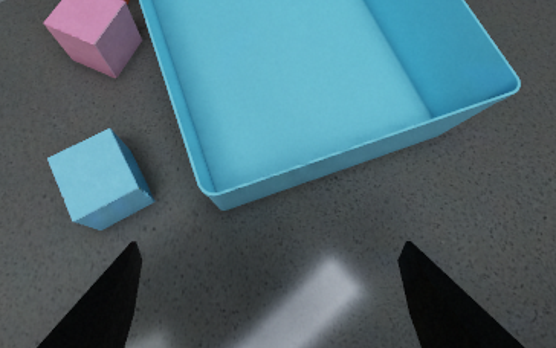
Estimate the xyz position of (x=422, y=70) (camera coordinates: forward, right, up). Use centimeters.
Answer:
(34.8, 14.0, 10.2)

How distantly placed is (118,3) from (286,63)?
17.4 centimetres

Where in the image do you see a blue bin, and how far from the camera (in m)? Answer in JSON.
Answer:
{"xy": [356, 55], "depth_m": 0.373}

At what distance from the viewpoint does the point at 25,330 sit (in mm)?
274

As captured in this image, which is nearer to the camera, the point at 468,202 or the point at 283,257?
the point at 283,257

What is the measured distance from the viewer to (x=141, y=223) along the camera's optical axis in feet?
1.007

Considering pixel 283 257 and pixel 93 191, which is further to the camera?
pixel 283 257

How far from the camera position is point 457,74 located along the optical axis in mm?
312

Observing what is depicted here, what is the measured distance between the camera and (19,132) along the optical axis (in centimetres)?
31.9

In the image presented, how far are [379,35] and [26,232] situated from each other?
404mm

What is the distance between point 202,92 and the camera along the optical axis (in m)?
0.345

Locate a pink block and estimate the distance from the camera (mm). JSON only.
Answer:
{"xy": [83, 29], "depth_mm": 293}

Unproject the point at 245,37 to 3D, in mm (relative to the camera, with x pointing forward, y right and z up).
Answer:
(368, -37, 150)

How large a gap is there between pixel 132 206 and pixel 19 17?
27.1cm

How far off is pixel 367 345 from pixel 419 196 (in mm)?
140

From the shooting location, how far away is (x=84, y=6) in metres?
0.300

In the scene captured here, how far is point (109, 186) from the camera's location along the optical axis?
26.0 centimetres

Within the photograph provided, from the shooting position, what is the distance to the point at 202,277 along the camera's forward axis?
0.300m

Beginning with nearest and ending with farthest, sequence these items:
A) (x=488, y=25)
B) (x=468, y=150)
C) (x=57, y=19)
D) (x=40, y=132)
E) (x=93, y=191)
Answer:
(x=93, y=191) < (x=57, y=19) < (x=40, y=132) < (x=468, y=150) < (x=488, y=25)

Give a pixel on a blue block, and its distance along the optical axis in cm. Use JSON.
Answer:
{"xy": [101, 167], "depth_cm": 26.3}
